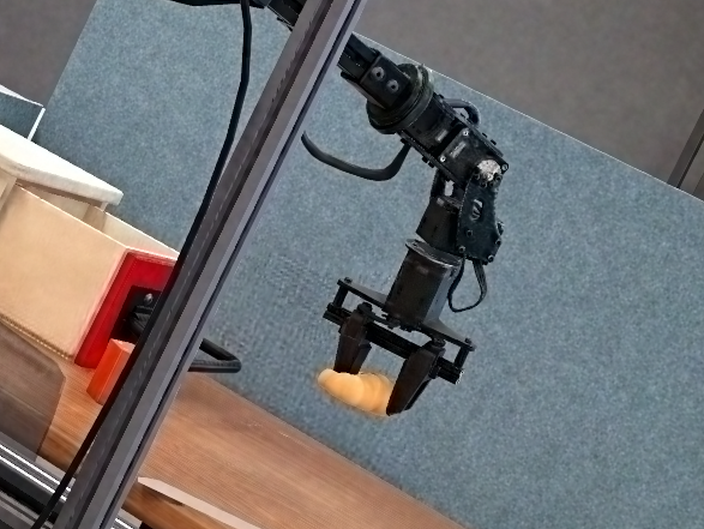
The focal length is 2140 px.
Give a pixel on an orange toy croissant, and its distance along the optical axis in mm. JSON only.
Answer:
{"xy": [365, 392], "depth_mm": 1394}

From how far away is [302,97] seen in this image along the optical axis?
100.2cm

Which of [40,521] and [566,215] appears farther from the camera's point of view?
[566,215]

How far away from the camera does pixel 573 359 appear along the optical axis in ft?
5.132

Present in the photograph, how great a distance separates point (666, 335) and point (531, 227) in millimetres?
131

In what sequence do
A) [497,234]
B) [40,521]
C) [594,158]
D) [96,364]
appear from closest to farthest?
[40,521]
[497,234]
[96,364]
[594,158]

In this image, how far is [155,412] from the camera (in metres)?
1.029

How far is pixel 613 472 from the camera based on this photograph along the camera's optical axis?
154.2 centimetres

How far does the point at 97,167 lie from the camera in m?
1.749

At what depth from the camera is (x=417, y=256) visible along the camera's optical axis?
1388mm

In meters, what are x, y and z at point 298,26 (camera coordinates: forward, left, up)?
(1.005, 0.025, 0.112)

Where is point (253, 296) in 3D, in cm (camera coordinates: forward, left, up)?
(167.6, 7.7, -2.5)

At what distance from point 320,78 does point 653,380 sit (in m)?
0.600

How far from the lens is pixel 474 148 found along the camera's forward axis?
4.455 feet

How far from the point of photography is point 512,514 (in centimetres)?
156.9

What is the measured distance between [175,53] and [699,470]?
0.544 m

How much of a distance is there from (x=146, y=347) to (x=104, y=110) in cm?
76.0

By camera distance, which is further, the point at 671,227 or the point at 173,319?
the point at 671,227
